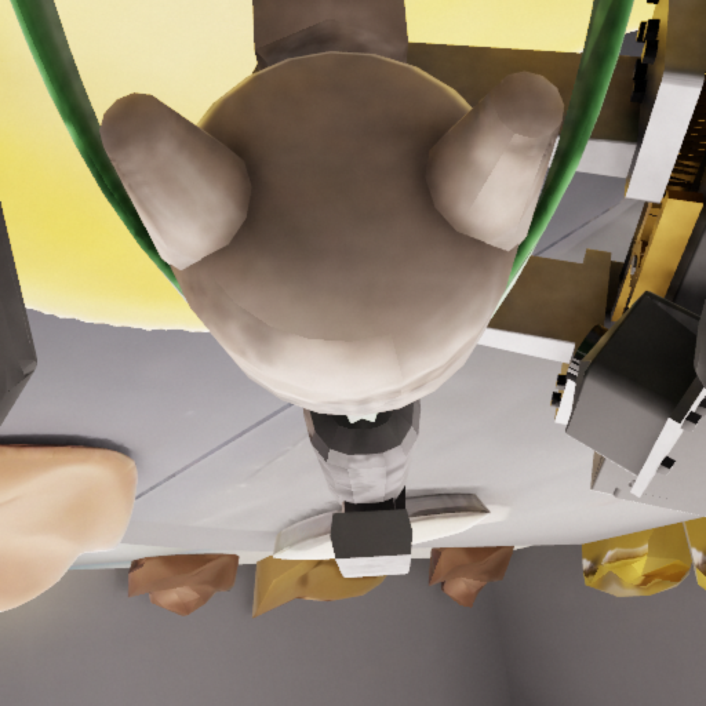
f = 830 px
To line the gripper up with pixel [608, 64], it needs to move 3.0 cm right.
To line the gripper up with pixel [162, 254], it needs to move 2.1 cm left.
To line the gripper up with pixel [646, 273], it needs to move 5.5 cm right.
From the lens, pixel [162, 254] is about 8.6 cm away.
